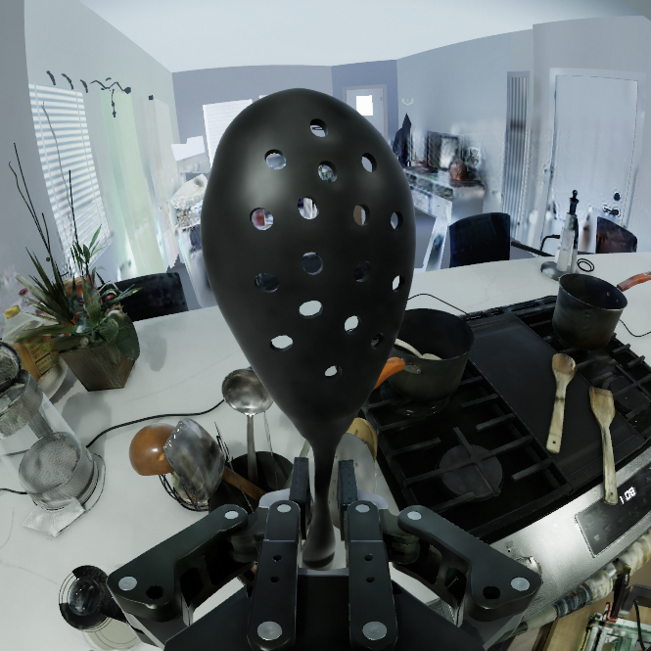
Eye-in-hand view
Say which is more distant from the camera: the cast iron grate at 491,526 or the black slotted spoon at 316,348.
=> The farther one is the cast iron grate.
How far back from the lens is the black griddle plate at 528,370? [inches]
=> 28.0 inches or so.
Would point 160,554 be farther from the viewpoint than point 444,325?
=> No.
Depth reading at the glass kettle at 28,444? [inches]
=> 16.3 inches.
